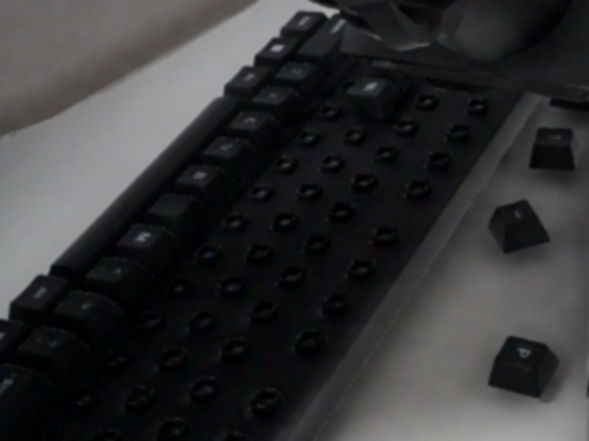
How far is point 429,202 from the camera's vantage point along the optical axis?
50.3 cm

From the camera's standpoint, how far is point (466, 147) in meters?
0.53

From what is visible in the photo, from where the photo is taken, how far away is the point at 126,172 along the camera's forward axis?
0.58 meters

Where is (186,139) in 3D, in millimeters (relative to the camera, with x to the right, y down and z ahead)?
(-42, -32, 550)

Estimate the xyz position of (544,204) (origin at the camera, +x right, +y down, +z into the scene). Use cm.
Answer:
(9.5, -0.6, 51.9)

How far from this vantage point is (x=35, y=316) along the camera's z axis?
1.577ft

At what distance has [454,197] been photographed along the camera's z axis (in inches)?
19.89

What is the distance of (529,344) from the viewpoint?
44.0cm

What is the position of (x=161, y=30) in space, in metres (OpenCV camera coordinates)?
(-0.028, -0.040, 0.290)

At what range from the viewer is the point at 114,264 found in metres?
0.49

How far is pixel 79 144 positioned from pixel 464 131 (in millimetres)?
172

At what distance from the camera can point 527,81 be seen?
1.458ft

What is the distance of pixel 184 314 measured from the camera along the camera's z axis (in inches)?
19.00
